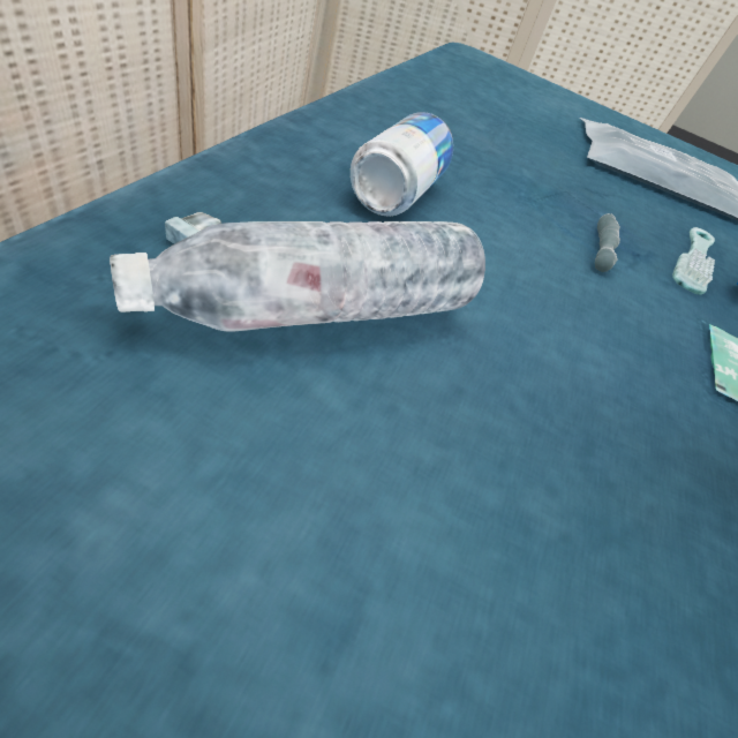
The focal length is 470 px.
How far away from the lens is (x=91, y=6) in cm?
56.2

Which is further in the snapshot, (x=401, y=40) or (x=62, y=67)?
(x=401, y=40)

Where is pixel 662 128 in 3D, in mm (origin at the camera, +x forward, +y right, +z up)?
(1352, 849, 695)

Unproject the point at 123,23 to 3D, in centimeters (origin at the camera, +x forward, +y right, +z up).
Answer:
(61.0, -32.0, 45.1)

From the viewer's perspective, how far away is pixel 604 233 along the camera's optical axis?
496 millimetres

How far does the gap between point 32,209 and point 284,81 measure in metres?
0.665

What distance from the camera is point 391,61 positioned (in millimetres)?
1158

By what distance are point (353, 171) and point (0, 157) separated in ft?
1.484

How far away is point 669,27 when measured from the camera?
1.161 meters

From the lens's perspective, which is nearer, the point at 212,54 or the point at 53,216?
the point at 53,216

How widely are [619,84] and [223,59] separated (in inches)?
41.32

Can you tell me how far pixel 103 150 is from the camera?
2.215 feet

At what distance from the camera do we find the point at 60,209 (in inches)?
25.92

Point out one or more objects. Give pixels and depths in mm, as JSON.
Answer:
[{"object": "clear plastic bottle", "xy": [218, 281], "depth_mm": 250}, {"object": "mint green brush", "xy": [694, 265], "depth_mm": 497}, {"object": "translucent plastic bag", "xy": [616, 144], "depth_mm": 692}, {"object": "grey stick", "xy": [609, 224], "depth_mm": 508}]

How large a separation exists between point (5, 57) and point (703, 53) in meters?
1.526

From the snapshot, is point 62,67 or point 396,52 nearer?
point 62,67

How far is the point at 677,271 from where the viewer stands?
498mm

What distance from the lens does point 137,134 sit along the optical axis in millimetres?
718
